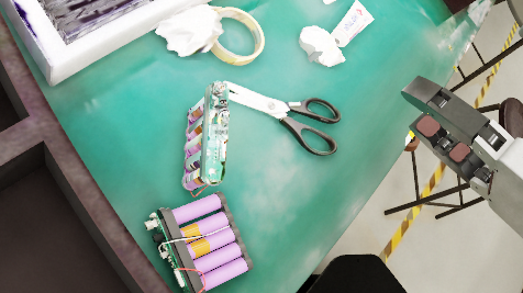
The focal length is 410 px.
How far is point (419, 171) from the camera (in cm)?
179.2
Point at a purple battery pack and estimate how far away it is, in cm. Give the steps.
Pixel: (166, 225)
Edges: (182, 206), (222, 283)
Size in pixels = sqrt((222 - 182)^2 + (283 - 206)^2) = 87 px
Physical size ≈ 10.2 cm
Depth = focal length * physical size / size in pixels = 410 * 10.2 / 87 = 48.1 cm
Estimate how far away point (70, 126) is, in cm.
45.3
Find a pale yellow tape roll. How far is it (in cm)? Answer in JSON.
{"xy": [232, 58], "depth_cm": 56.2}
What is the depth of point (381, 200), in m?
1.64
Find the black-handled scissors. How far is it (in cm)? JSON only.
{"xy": [269, 106], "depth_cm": 57.1}
